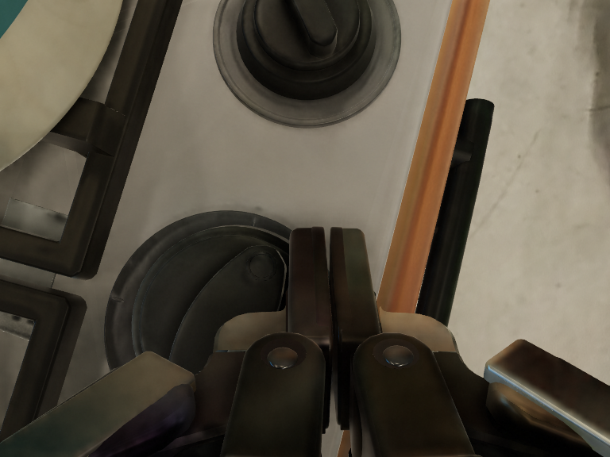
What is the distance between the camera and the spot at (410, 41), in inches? 6.4 in.
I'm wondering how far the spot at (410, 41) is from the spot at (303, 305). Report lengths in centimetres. 9.3 cm.
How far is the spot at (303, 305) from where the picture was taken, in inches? 3.9 in.
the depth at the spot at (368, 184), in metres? 0.158 m.
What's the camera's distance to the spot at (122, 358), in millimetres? 149 mm.
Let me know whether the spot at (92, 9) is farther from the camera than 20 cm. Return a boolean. False
